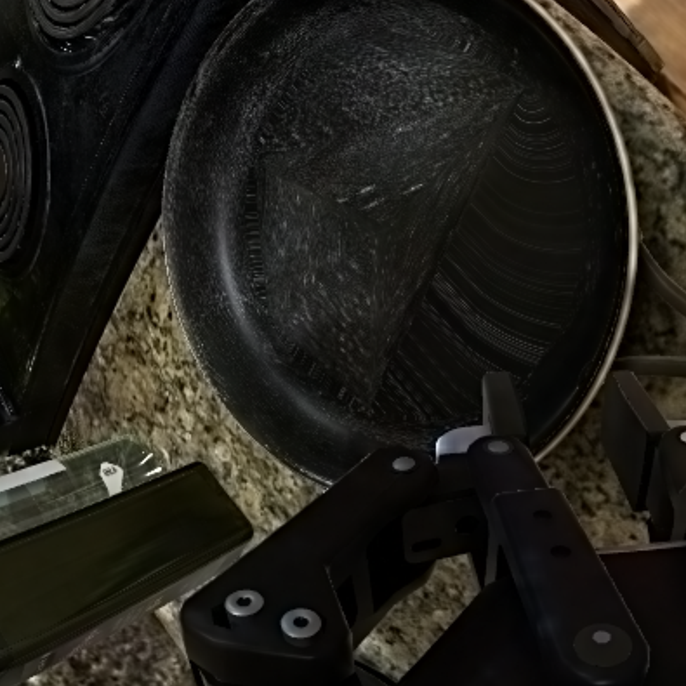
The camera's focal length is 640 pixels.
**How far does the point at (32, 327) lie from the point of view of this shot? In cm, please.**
48.2 cm

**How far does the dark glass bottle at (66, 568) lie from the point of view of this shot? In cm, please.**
34.8 cm

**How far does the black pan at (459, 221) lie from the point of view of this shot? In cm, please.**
30.0 cm

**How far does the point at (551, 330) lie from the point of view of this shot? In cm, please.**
28.4 cm

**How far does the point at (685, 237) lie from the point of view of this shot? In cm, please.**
24.0 cm

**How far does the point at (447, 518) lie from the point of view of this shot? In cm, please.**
11.6 cm

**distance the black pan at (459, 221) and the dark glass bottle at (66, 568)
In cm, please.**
30.2 cm

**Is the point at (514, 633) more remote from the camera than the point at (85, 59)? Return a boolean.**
false

